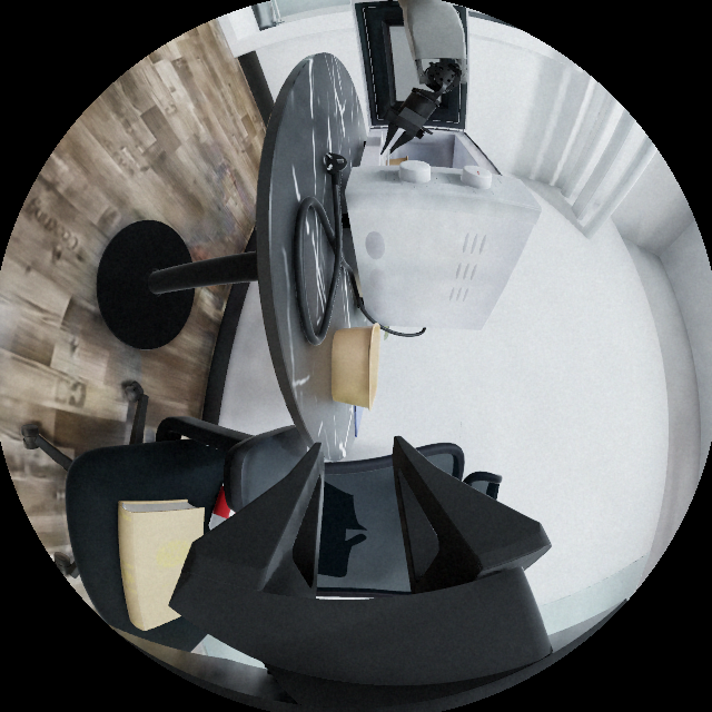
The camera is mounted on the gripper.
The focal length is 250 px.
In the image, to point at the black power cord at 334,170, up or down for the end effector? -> Up.
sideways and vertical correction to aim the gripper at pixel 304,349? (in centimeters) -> Left by 4.2 cm, up by 0.5 cm.
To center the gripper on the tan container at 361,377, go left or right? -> Right.
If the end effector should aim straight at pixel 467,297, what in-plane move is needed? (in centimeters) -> Right by 19.5 cm, up by 2.3 cm.
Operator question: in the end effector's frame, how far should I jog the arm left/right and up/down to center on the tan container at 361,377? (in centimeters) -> Right by 1.0 cm, down by 5.8 cm.
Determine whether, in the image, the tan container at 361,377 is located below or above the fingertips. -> Above.
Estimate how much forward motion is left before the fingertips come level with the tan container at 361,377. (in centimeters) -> 18.3 cm.
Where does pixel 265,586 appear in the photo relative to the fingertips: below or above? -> Below.
